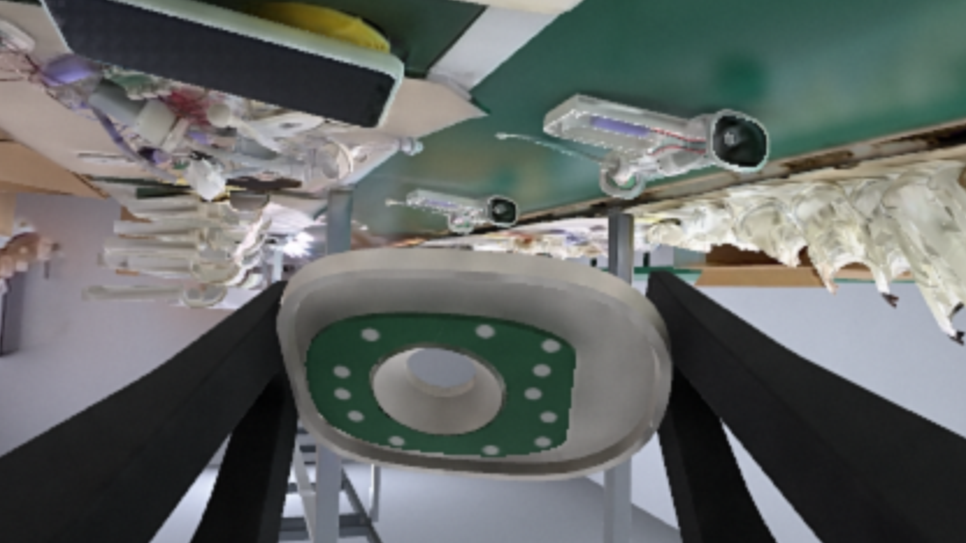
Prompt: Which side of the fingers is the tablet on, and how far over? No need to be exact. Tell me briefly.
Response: Estimate: 11 cm left.

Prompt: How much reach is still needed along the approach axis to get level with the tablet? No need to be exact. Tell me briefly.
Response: About 24 cm along the axis.

